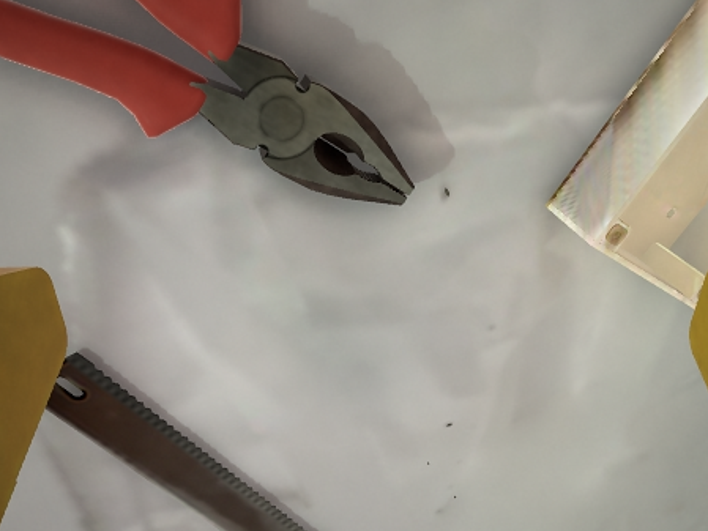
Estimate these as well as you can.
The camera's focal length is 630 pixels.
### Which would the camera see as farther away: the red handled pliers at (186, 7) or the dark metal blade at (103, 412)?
dark metal blade

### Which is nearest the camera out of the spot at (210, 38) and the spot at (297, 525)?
spot at (210, 38)

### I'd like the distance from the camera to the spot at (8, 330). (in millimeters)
81

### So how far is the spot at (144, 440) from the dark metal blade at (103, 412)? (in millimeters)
21

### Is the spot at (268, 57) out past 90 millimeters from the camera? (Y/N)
Y.

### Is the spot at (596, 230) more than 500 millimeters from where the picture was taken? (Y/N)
N.

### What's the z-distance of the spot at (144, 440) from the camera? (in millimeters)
252

